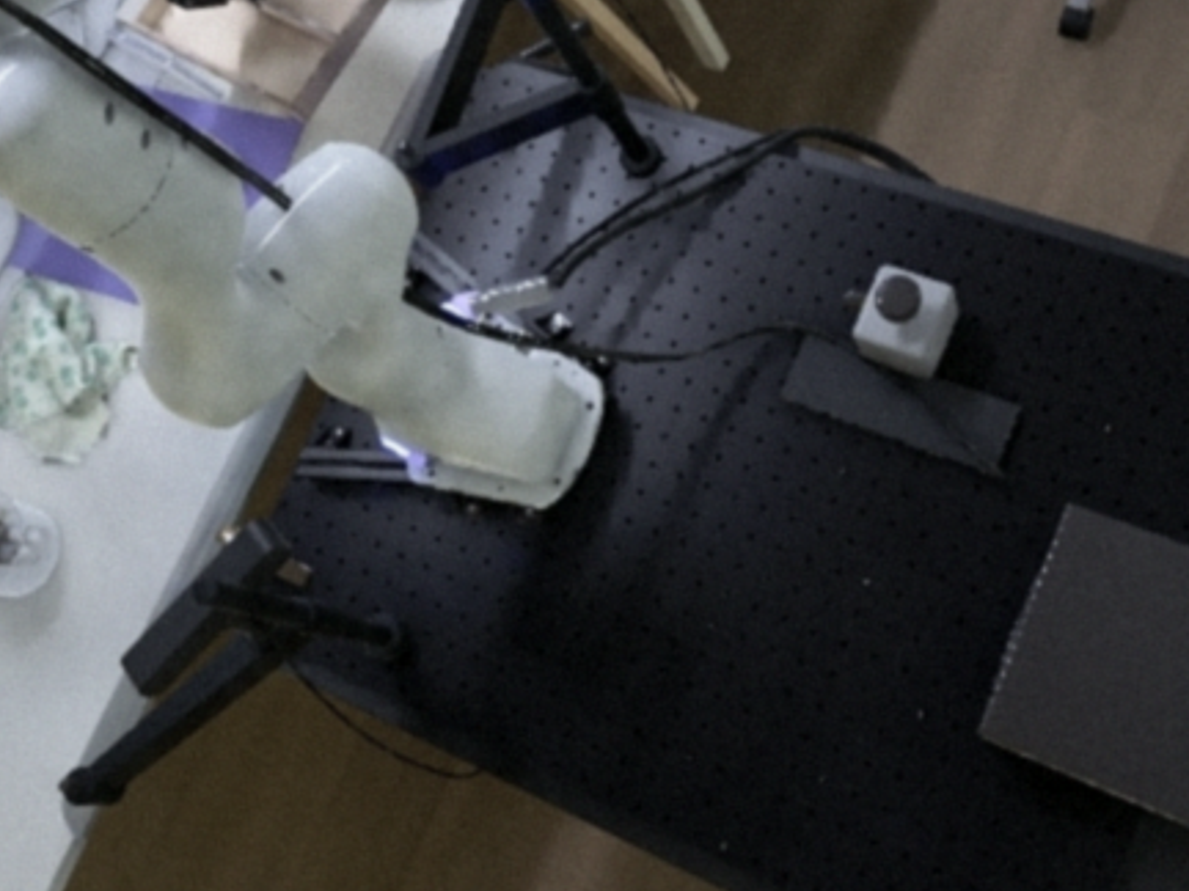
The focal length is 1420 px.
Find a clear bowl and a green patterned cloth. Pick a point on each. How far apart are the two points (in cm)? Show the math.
Clear bowl: pixel (34, 529), depth: about 154.5 cm
Green patterned cloth: pixel (48, 339), depth: about 159.9 cm
Difference across the image: about 21.0 cm
Depth difference = 159.9 - 154.5 = 5.4 cm
Straight-line distance = sqrt(difference across the image^2 + depth difference^2) = sqrt(21.0^2 + 5.4^2) = 21.7 cm
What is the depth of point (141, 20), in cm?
153.7
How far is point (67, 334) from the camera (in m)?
1.649
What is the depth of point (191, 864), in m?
2.229
